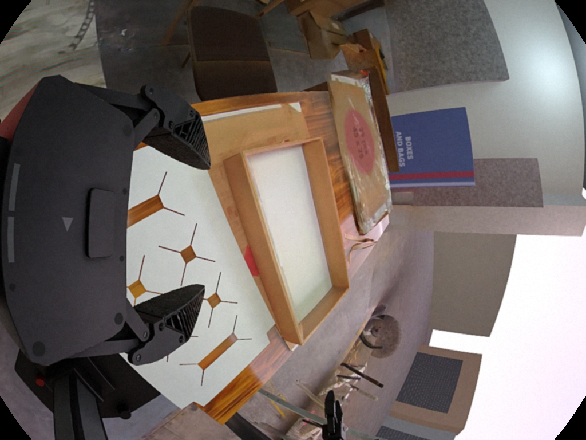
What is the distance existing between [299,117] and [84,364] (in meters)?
1.076

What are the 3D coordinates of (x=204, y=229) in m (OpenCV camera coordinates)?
(-0.167, 0.018, 0.422)

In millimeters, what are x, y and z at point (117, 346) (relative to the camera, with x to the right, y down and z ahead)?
(-80, 57, 75)

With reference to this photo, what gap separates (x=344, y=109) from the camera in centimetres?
80.1

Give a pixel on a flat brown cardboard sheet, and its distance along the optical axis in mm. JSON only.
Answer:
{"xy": [247, 128], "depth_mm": 483}

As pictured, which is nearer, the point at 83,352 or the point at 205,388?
the point at 83,352

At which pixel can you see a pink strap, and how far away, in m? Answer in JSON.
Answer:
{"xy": [368, 241], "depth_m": 0.964}

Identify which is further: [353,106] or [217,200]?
[353,106]

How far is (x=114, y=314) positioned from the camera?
61mm

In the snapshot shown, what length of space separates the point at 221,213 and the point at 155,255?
15.2cm

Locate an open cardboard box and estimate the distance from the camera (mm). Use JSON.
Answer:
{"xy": [313, 278], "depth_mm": 668}

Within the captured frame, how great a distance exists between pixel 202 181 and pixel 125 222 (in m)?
0.367

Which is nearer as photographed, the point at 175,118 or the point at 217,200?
the point at 175,118

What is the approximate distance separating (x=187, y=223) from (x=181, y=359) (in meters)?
0.272

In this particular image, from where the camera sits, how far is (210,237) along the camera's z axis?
17.02 inches

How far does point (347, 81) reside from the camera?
0.836m

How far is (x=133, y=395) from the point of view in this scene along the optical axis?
60.1 centimetres

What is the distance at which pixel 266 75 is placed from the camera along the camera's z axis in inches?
35.84

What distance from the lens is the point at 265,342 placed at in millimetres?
539

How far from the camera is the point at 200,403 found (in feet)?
1.272

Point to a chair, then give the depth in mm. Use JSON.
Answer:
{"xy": [228, 44], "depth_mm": 749}
